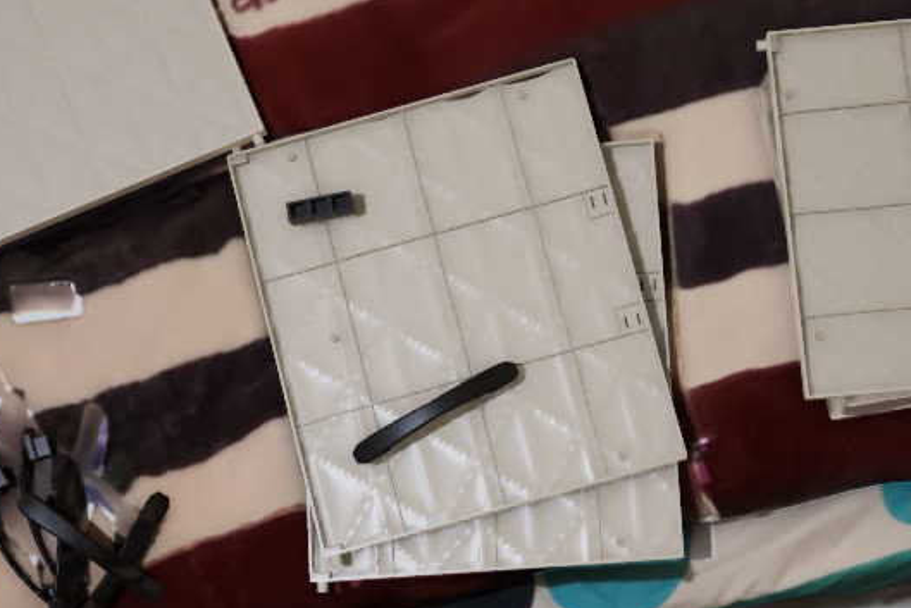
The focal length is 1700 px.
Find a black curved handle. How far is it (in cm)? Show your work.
Pixel: (365, 452)
Endpoints: (354, 457), (514, 366)
Apparent size = √((514 − 354)² + (457 − 366)²) = 184 px
True size ≈ 11.9 cm
Distance from the camera = focal length × true size ÷ apparent size = 1700 × 11.9 ÷ 184 = 109.9 cm
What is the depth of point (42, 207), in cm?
112.8
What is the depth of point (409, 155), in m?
1.14
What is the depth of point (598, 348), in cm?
110.9
